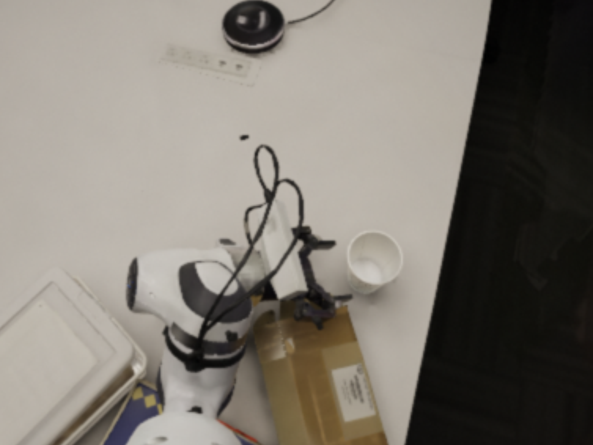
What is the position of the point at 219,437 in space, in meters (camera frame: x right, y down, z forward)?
(-0.061, 0.168, 0.400)

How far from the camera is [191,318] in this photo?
1.877 ft

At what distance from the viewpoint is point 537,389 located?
155.6cm

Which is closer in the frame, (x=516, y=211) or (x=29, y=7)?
(x=29, y=7)

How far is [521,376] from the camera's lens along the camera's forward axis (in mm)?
1568

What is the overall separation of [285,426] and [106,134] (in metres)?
0.656

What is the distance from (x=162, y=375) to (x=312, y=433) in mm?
260

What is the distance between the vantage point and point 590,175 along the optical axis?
1.829m

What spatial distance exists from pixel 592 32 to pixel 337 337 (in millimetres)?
1901

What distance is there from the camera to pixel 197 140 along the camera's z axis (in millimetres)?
1012

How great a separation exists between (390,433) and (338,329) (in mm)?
179

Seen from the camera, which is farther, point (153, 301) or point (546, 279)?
point (546, 279)

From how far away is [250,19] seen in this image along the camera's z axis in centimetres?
108.6

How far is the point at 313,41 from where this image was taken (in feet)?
3.655

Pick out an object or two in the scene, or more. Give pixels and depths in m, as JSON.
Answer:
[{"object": "white paper", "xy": [33, 357], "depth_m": 0.724}, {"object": "white lidded plastic container", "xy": [140, 364], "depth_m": 0.846}, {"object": "paper cup", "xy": [383, 261], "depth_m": 0.890}]

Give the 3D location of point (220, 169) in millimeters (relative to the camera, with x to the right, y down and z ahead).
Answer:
(-149, -105, 990)

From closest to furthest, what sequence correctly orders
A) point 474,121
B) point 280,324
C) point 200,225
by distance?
point 280,324
point 200,225
point 474,121

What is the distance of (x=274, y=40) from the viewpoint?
1077 millimetres
